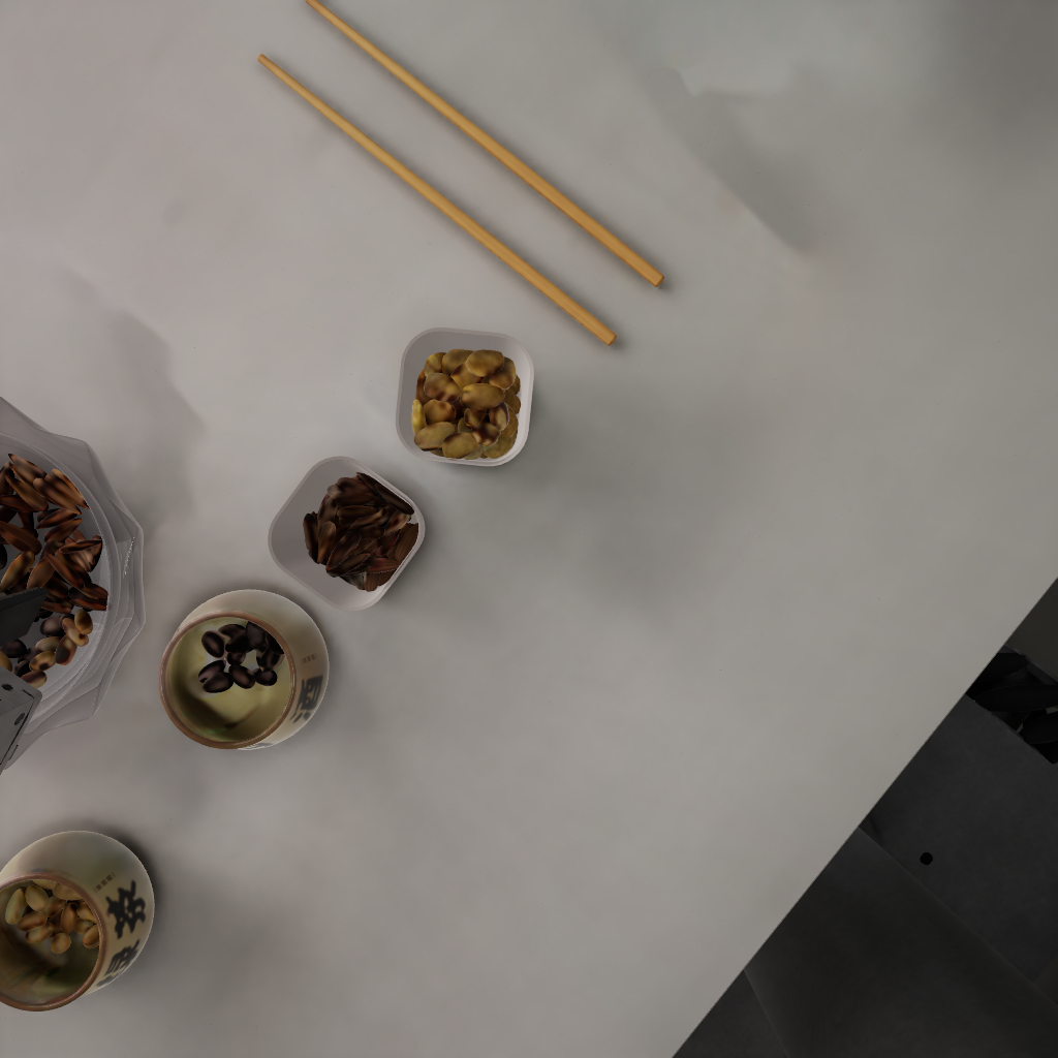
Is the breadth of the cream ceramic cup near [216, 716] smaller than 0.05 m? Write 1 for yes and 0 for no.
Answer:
0
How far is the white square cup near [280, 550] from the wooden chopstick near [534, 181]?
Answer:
0.233 m.
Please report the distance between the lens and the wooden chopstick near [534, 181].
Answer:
0.535 m.
